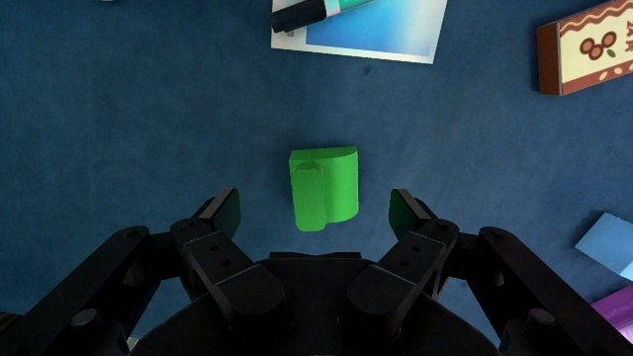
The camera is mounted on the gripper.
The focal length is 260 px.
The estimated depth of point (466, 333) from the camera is 6.0 centimeters.
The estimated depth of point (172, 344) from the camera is 5.7 centimeters.
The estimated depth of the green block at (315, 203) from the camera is 22.0 centimeters.
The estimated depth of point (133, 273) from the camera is 9.6 centimeters.
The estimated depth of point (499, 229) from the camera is 9.8 centimeters.
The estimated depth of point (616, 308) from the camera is 31.2 centimeters.
